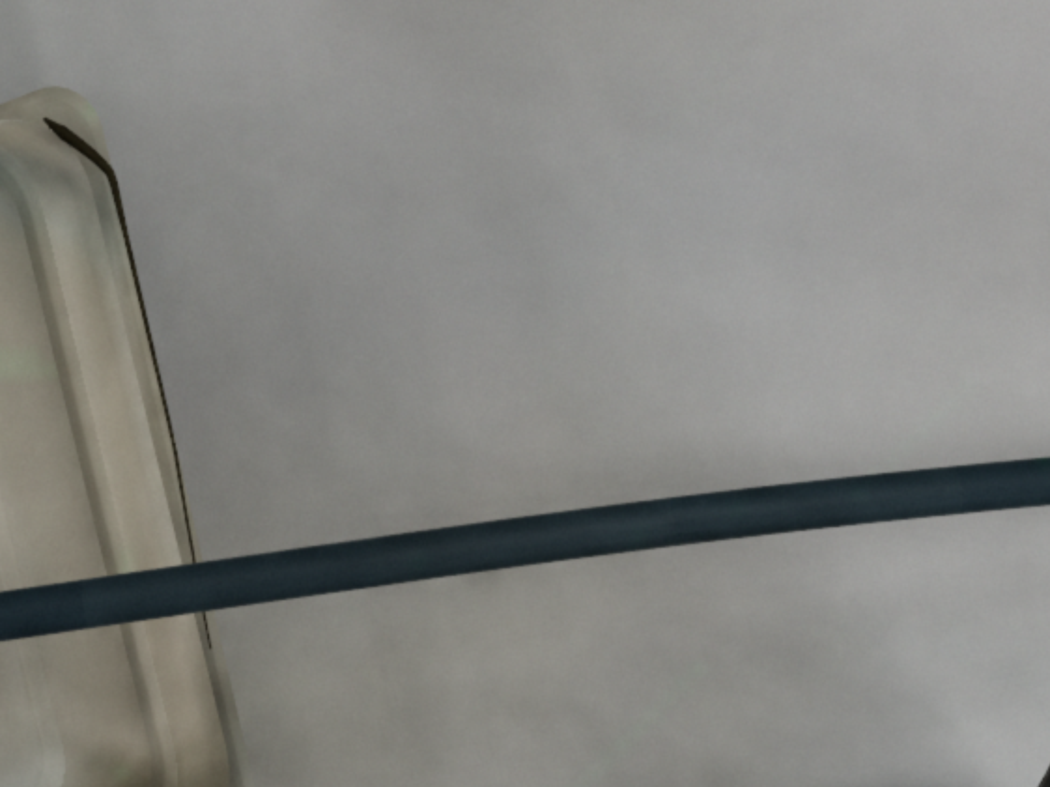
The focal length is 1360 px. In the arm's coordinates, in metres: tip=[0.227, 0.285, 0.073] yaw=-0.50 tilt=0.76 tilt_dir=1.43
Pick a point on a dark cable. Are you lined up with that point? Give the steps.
Dark cable: pixel (602, 526)
Spot straight below the gripper: (646, 516)
Offset right in the image ≈ -0.006 m
Offset up in the image ≈ -0.001 m
Image right, in the arm's axes = (cos(yaw), sin(yaw)) = (cos(-0.50), sin(-0.50)) = (0.878, -0.479)
Image up, in the arm's axes = (-sin(yaw), cos(yaw)) = (0.479, 0.878)
Move = offset right × image right + offset up × image up = -0.006 × (0.878, -0.479) + (-0.001) × (0.479, 0.878) = (-0.006, 0.002) m
Goal = tip + move = (0.227, 0.285) + (-0.006, 0.002) = (0.221, 0.287) m
Distance to move = √((-0.006)² + 0.002²) = 0.006 m
Lined up (within 0.02 m)? 0.006 < 0.02, so yes
